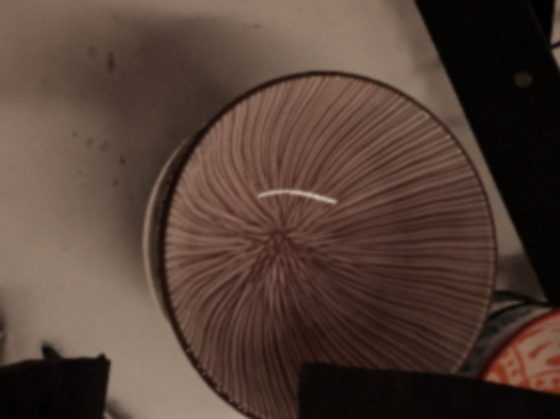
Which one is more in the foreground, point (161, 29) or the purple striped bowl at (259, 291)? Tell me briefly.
That's the purple striped bowl at (259, 291).
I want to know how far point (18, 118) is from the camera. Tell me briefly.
It's roughly 18.0cm from the lens.
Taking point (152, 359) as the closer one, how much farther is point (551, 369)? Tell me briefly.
Looks like 4.0cm.
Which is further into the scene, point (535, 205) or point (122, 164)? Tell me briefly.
Probably point (535, 205).
